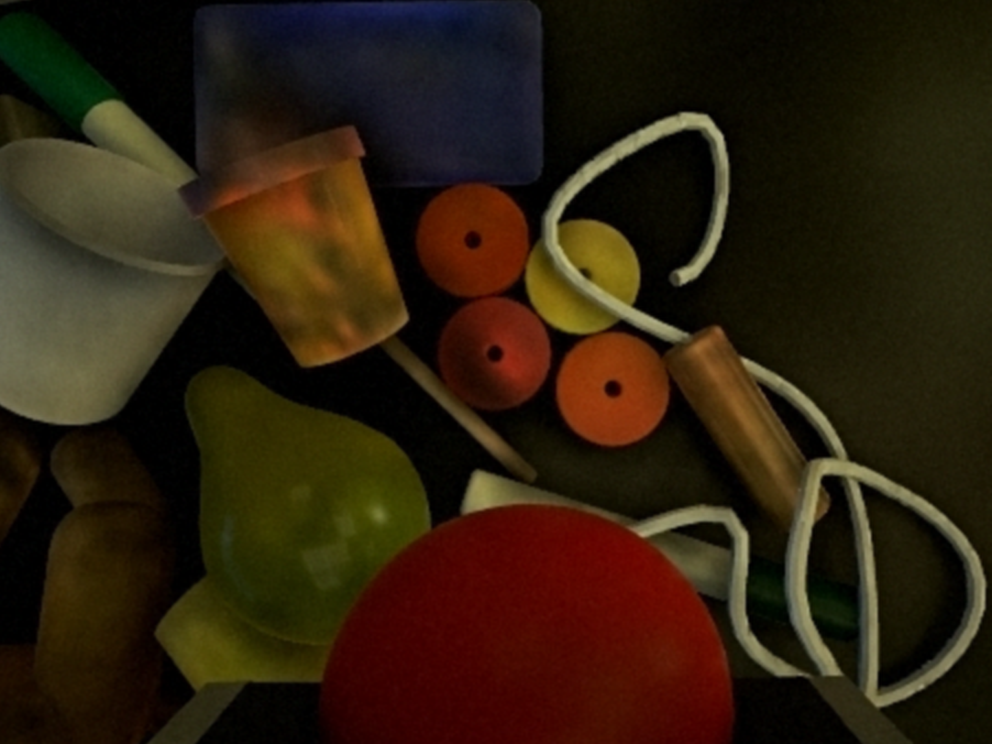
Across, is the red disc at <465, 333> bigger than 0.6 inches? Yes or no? yes
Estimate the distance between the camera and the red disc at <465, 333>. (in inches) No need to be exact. 8 inches
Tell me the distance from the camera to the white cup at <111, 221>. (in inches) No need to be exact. 8 inches
